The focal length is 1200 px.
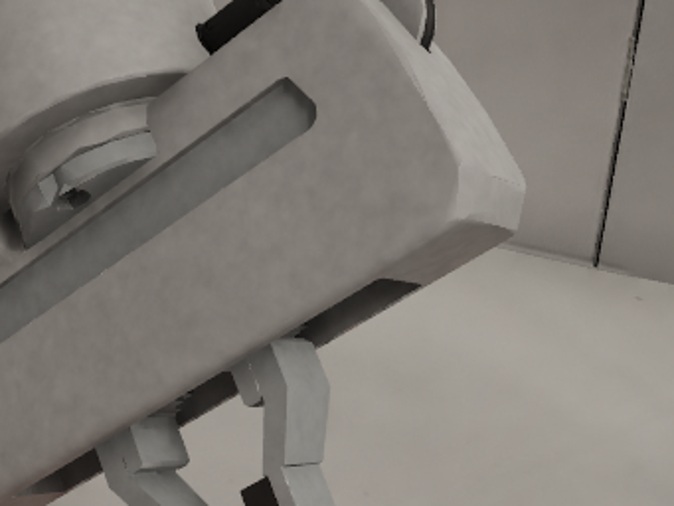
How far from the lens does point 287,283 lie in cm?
28.7

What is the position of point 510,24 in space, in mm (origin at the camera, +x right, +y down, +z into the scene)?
(123, -162, 876)

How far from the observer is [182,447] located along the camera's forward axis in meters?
0.332

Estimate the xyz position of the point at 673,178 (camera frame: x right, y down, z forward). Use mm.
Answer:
(236, -52, 873)

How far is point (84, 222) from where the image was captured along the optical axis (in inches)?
12.73

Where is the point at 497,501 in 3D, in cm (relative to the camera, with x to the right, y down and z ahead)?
(8.5, 13.2, 64.1)

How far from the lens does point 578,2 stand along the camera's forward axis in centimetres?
85.2

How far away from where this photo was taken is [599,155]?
0.885m

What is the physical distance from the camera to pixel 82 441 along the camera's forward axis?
1.043 feet

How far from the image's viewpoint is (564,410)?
73.0 centimetres

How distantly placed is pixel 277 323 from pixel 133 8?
0.094 meters

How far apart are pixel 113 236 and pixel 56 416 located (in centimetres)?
5.2

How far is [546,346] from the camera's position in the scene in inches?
31.57

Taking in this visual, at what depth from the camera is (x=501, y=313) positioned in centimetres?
84.2

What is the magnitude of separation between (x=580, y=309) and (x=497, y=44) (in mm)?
200
